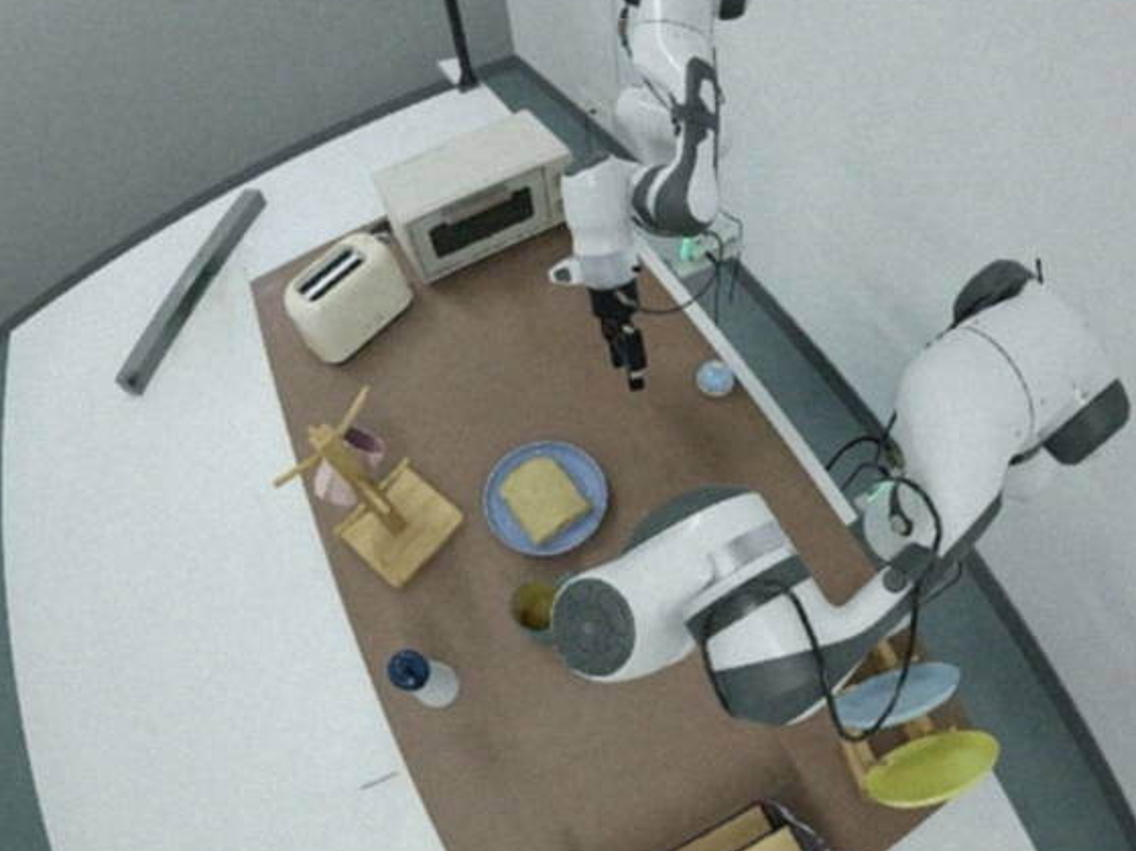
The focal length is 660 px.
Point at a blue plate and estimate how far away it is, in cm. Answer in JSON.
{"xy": [509, 531], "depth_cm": 106.3}
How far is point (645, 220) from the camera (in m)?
0.872
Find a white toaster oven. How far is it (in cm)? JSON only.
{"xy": [494, 210], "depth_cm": 124.5}
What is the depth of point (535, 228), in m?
1.333
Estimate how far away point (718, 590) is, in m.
0.426
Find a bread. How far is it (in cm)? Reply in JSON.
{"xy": [551, 486], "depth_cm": 107.3}
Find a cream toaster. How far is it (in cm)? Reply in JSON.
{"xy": [324, 303], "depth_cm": 114.4}
